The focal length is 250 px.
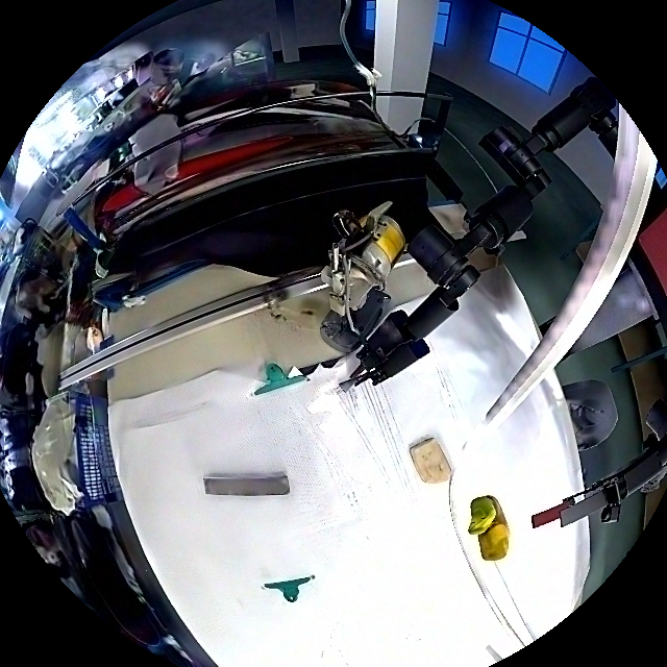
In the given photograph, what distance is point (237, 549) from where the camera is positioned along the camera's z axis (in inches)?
18.96

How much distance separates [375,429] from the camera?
595 mm

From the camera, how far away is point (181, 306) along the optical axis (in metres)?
0.735

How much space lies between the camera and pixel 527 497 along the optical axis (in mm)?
489

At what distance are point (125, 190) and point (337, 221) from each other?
101.3 centimetres

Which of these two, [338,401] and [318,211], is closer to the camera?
[338,401]

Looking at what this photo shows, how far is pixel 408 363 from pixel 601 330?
67.4 cm

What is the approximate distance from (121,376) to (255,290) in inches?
23.01

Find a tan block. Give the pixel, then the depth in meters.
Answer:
(437, 470), 0.534 meters

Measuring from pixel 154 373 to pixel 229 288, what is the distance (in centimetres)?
37.3

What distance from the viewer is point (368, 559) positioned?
0.472 meters

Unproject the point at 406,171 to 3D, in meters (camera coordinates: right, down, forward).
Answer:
(0.311, -0.685, 0.889)

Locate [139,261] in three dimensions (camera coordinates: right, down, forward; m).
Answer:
(-0.734, -0.273, 0.733)

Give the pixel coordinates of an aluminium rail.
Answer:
(125,351)

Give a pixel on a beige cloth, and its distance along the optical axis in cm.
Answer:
(58,418), 88.9 cm

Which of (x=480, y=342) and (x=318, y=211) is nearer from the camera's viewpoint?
(x=480, y=342)

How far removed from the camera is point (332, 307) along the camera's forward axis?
535 millimetres

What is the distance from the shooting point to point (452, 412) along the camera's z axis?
1.966 feet

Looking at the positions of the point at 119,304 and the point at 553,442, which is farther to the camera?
the point at 119,304

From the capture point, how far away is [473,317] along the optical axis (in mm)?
687
